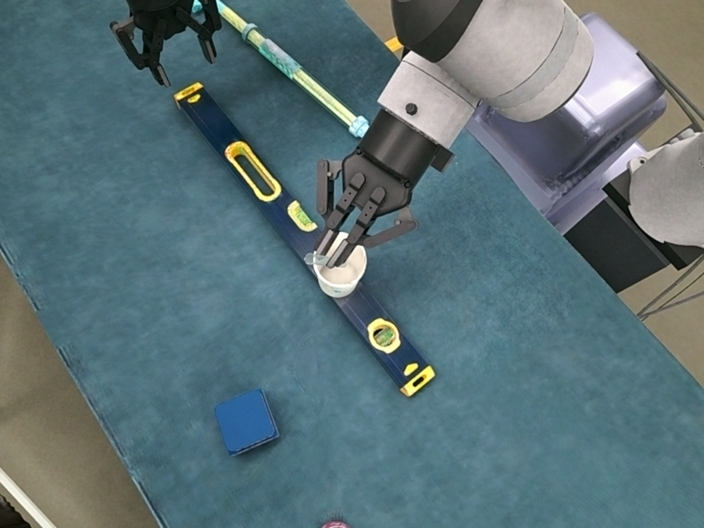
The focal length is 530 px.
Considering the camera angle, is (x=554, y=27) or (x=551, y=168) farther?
(x=551, y=168)

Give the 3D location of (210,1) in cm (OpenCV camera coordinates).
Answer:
(-18.4, -34.3, 68.8)

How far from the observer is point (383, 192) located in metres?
0.542

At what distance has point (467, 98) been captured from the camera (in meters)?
0.501

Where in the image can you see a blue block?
(254, 418)

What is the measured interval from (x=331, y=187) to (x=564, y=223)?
2.700 feet

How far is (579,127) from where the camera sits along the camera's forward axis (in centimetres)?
87.5

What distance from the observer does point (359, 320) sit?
2.384ft

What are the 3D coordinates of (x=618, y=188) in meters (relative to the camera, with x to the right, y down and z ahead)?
(0.419, -0.118, 0.829)

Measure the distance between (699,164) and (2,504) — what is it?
54.33 inches

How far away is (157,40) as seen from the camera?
0.674m

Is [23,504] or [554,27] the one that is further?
[23,504]

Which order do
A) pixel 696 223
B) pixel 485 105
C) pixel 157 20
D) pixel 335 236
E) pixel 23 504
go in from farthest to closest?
pixel 23 504
pixel 485 105
pixel 696 223
pixel 157 20
pixel 335 236

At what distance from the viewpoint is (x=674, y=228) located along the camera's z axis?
78.0cm

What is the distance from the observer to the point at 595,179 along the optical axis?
1187 mm

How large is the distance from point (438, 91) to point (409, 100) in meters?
0.028

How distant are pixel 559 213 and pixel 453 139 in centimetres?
77.8

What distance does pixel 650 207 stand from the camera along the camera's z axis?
790 mm
